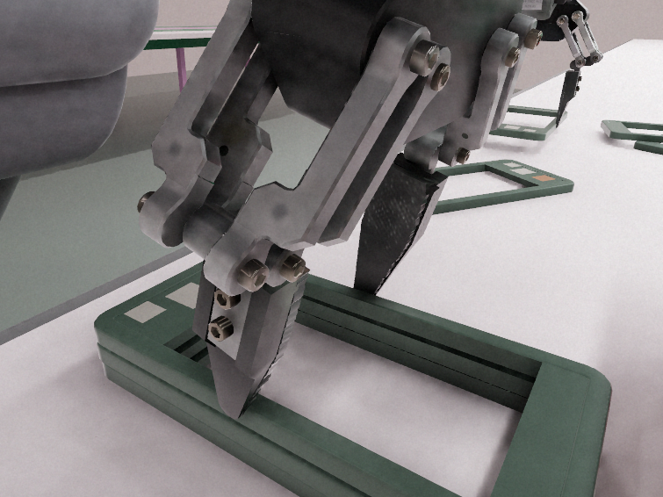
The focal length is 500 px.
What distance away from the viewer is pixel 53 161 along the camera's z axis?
26.2cm

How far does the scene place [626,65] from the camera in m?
1.49

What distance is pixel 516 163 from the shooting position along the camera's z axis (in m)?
0.44

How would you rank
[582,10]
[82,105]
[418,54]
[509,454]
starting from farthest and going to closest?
[582,10]
[82,105]
[509,454]
[418,54]

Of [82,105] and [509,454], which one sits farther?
[82,105]

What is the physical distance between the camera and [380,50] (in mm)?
78

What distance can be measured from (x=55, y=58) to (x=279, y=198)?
169 mm

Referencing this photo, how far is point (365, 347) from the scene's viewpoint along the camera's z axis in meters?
0.20

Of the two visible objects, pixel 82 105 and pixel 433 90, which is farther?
pixel 82 105

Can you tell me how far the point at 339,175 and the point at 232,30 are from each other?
3.6 centimetres

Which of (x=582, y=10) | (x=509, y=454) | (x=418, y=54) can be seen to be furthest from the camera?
(x=582, y=10)

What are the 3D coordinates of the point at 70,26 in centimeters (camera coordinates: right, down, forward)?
(-10.3, -8.7, 19.0)

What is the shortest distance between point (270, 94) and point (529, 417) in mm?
113

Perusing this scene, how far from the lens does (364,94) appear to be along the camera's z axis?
0.08m

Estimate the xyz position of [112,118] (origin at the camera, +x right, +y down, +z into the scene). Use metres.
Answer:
(-0.118, -0.070, 0.262)

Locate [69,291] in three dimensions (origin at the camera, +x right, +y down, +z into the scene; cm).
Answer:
(-89.0, 14.3, 167.2)

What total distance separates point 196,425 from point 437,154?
0.12 meters

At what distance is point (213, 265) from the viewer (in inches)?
3.22

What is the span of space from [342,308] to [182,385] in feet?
0.24

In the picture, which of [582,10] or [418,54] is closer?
[418,54]

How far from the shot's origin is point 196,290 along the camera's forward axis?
7.96 inches

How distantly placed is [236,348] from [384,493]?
5.1 centimetres

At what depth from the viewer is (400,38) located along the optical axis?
7.6 centimetres
